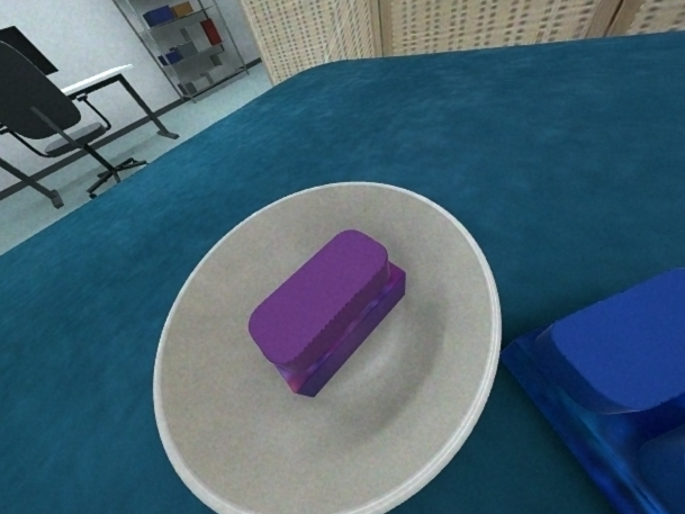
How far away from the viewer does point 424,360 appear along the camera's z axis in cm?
8.8

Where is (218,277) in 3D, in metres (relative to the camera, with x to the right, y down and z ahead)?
(-0.059, 0.010, 0.112)

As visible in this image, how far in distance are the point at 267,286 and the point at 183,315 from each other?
40mm

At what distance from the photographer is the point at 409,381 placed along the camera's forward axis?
0.087 metres

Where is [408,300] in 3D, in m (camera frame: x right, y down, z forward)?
(0.032, 0.021, 0.111)

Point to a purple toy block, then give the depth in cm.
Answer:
(316,307), 7.9 cm

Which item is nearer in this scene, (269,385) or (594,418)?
(594,418)

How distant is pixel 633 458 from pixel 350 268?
0.093m

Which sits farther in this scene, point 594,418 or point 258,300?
point 258,300

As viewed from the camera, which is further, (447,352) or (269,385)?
(269,385)

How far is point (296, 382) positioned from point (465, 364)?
0.181ft

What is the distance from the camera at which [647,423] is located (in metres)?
0.063

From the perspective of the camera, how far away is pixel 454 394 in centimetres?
6.2

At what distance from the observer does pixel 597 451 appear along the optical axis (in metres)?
0.066

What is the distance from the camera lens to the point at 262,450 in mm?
73

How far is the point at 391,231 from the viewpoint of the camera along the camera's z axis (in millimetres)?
116

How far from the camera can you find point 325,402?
0.315 feet
